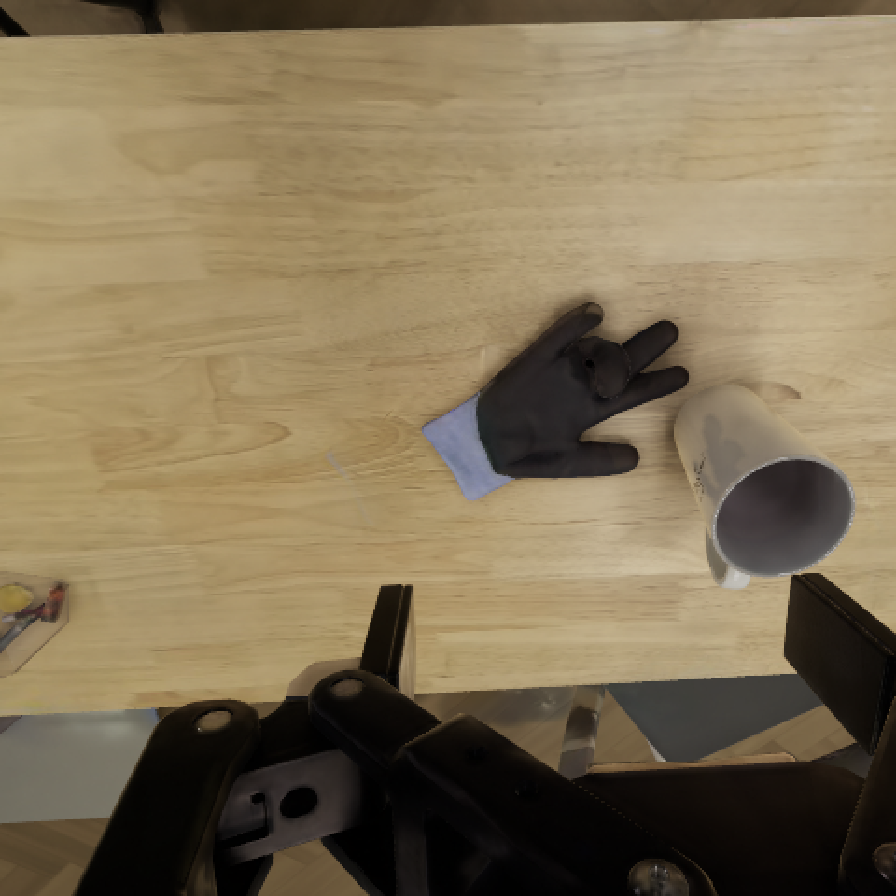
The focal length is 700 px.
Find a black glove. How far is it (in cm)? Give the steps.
Position in the image: (521, 406)
Endpoints: (464, 497), (677, 329)
Size in the image = sqrt((677 - 464)^2 + (497 - 329)^2) = 271 px
True size ≈ 19.6 cm
Distance from the camera = focal length * true size / size in the image = 700 * 19.6 / 271 = 50.6 cm
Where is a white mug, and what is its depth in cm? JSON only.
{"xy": [775, 514], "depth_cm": 46.4}
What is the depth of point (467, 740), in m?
0.09
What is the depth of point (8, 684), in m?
0.60
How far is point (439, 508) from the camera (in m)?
0.54
